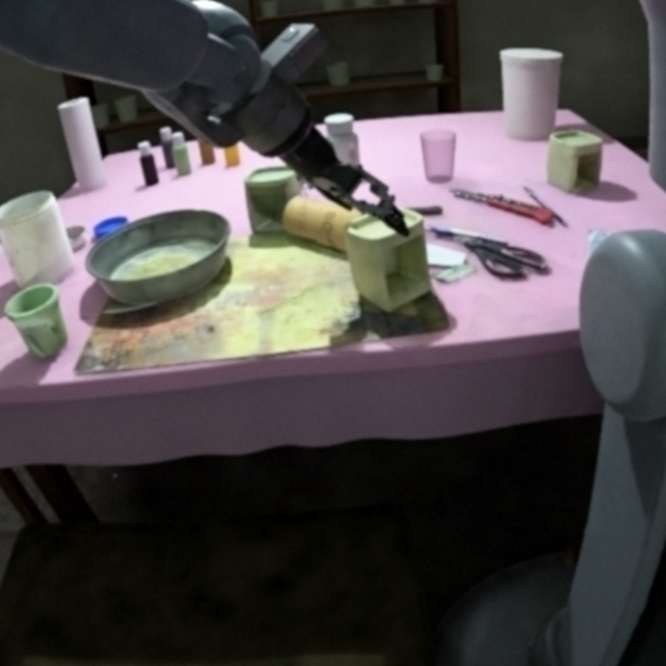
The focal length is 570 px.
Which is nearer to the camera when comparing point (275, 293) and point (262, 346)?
point (262, 346)

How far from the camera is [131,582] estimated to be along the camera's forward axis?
71.3 cm

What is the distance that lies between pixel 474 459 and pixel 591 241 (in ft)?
2.458

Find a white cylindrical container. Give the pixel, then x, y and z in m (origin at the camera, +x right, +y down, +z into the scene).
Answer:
[42, 229], at (-0.450, -0.152, 0.798)

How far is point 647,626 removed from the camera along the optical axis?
1.455 feet

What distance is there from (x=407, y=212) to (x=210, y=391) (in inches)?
12.62

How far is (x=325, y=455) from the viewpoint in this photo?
144.5cm

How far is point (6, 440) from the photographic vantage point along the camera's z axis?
708 millimetres

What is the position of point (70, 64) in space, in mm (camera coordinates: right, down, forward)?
(-154, -151, 280)

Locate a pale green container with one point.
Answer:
[572,177]

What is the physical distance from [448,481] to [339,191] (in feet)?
3.129

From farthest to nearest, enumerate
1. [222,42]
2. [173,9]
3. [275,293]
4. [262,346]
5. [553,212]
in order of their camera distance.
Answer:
[553,212]
[275,293]
[262,346]
[222,42]
[173,9]

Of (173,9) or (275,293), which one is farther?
(275,293)

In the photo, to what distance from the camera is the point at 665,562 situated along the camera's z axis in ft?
1.349

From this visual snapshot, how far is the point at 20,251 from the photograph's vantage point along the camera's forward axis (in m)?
0.795

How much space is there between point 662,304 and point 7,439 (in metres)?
0.785

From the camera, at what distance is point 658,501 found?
0.384m

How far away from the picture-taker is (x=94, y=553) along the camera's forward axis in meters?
0.755

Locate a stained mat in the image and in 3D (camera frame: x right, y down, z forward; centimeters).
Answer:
[271, 274], at (-8.6, -8.1, 78.8)

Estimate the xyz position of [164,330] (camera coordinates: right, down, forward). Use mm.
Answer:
(-213, -1, 701)
